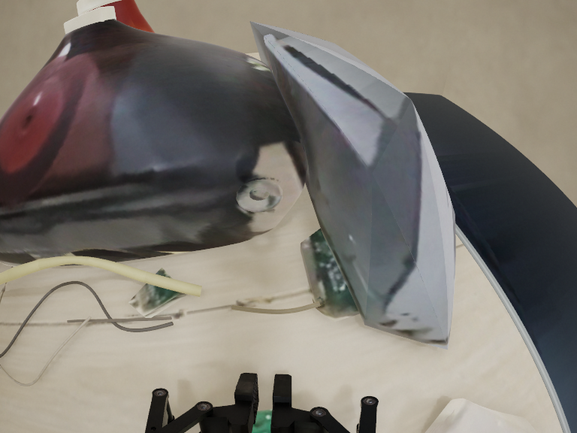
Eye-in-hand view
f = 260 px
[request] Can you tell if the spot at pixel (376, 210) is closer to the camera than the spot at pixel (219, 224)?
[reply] yep
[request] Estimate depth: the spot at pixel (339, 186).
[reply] It's roughly 0.11 metres from the lens.
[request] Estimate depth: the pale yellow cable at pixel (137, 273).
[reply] 0.14 metres, roughly.
